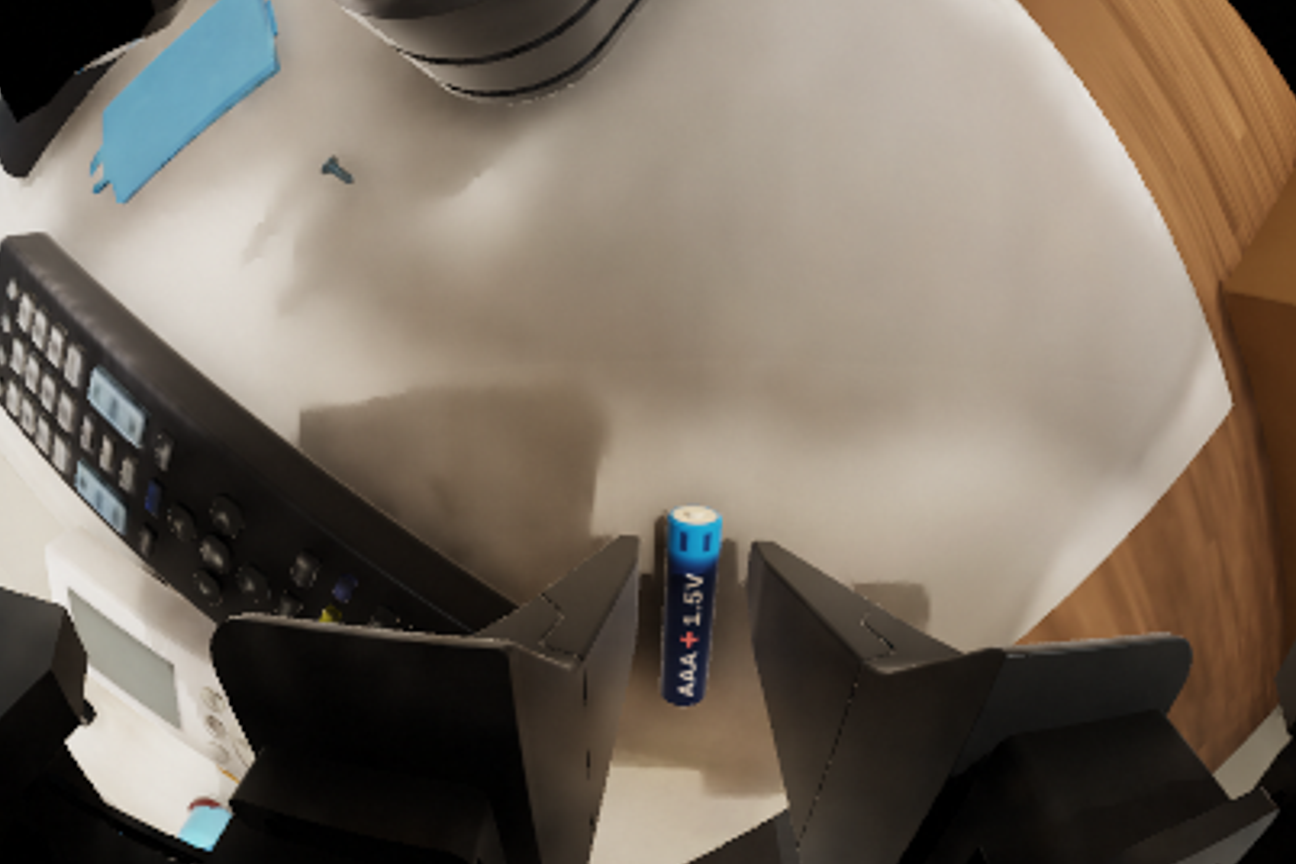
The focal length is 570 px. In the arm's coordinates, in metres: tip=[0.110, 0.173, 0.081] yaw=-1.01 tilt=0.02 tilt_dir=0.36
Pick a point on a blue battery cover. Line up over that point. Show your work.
Blue battery cover: at (204, 69)
Where the gripper would land: (691, 543)
Offset right in the picture ≈ -0.115 m
Offset up in the picture ≈ 0.116 m
Picture right, in the arm's axes = (cos(yaw), sin(yaw)) = (cos(-1.01), sin(-1.01)) = (0.532, -0.847)
Picture up, in the arm's axes = (-sin(yaw), cos(yaw)) = (0.847, 0.532)
Move = offset right * picture right + offset up * picture up = -0.115 * (0.532, -0.847) + 0.116 * (0.847, 0.532) = (0.037, 0.159) m
Goal = tip + move = (0.110, 0.173) + (0.037, 0.159) = (0.147, 0.332) m
Distance to move = sqrt(0.037^2 + 0.159^2) = 0.163 m
Lined up before moving (within 0.02 m)? 0.163 >= 0.02, so no
